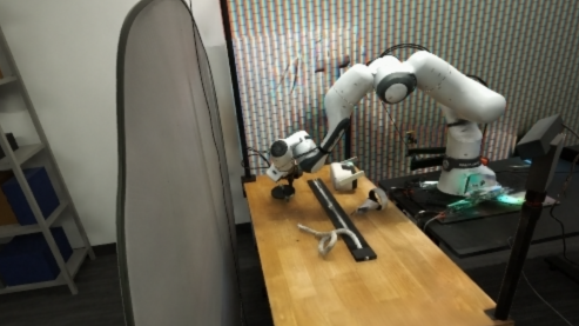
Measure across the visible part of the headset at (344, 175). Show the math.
Physical size ≈ 14.4 cm
Edge pixels: (331, 179), (363, 170)
Size in pixels = √((363 − 331)² + (179 − 170)²) = 33 px
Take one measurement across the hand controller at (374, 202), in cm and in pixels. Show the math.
Physical size ≈ 11.5 cm
Edge pixels: (363, 214), (384, 193)
Size in pixels = √((384 − 363)² + (214 − 193)²) = 30 px
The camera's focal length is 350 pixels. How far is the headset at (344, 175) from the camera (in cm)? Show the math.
Distance from the camera = focal length × physical size ÷ size in pixels = 350 × 14.4 ÷ 33 = 152.7 cm
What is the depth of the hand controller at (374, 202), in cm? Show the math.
Distance from the camera = focal length × physical size ÷ size in pixels = 350 × 11.5 ÷ 30 = 134.2 cm
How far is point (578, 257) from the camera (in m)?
2.111
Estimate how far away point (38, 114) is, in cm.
228.0
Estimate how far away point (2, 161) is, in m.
2.051
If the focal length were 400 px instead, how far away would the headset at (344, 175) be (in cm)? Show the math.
Distance from the camera = focal length × physical size ÷ size in pixels = 400 × 14.4 ÷ 33 = 174.5 cm
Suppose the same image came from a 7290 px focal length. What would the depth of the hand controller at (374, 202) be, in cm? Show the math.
Distance from the camera = focal length × physical size ÷ size in pixels = 7290 × 11.5 ÷ 30 = 2794.5 cm
